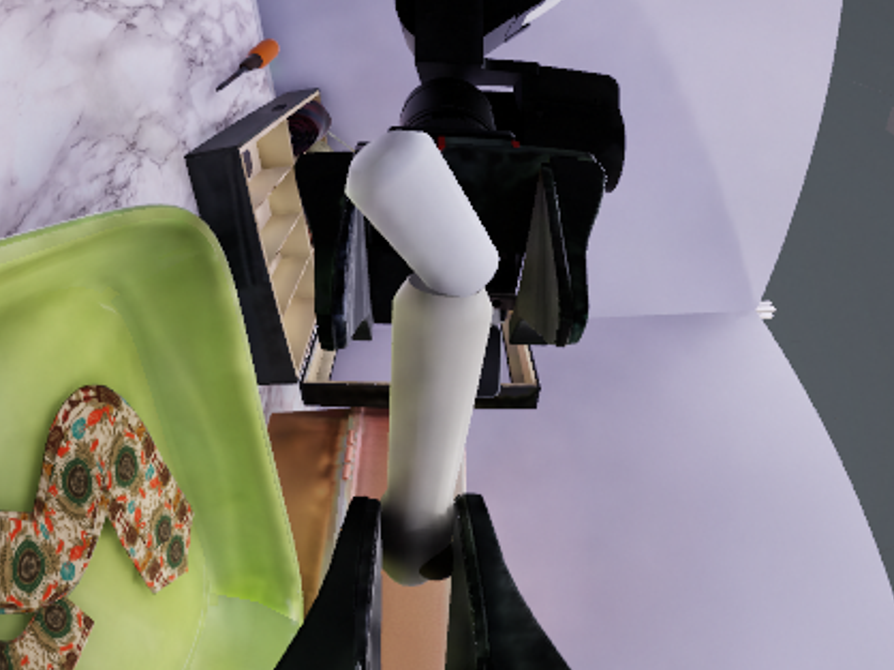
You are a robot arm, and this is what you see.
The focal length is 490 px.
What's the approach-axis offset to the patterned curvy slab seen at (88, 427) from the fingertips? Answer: 9.8 cm.
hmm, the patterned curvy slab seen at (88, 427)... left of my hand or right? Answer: Left.
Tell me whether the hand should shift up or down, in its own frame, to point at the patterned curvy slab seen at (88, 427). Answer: Down.
